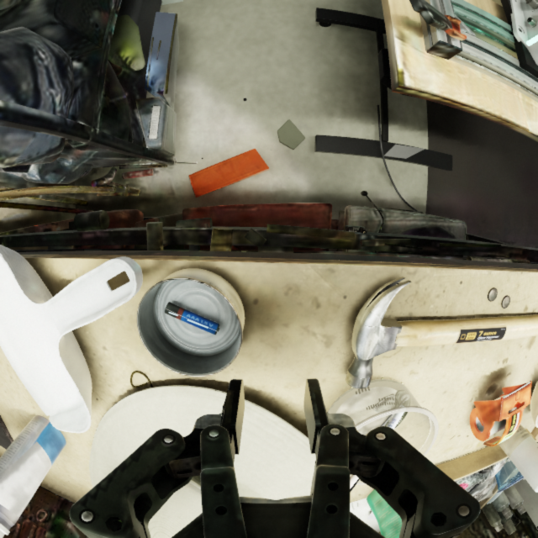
Sideways and up-down adjustment to point the claw at the orange red tape dispenser? Write numbers in words. Right by twenty-seven centimetres / down by twelve centimetres.
Does the ray from the fingers go within 3 centimetres of the hammer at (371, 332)? No.
How far are the tips of the gripper jaws from the white dustpan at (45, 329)? Write numbers in words. Twenty-eight centimetres.
From the tips of the fingers, how far is it to the point at (75, 218)? Write numbers in words. Thirty-nine centimetres.
How far must the end effector move forward until its tips are level with the orange red tape dispenser? Write numbers in words. Five centimetres.
